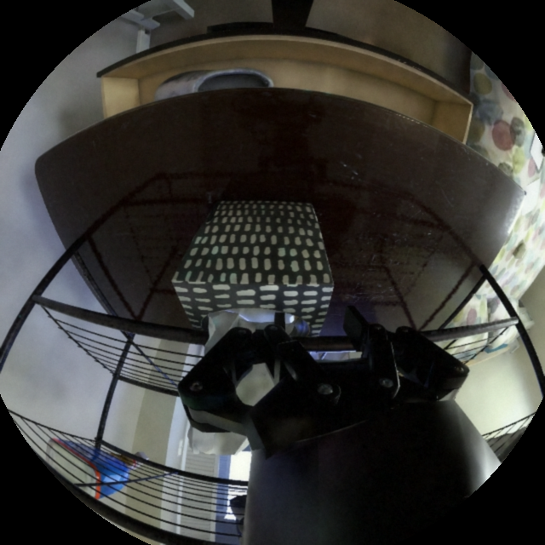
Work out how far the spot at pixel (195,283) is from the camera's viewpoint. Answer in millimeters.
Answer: 129 millimeters
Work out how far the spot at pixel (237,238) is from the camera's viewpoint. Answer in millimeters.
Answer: 160 millimeters
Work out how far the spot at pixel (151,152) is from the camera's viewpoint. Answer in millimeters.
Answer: 177 millimeters
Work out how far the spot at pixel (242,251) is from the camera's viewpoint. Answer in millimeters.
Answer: 148 millimeters
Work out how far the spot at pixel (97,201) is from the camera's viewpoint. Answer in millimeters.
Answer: 211 millimeters
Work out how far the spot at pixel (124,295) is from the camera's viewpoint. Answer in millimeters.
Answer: 353 millimeters
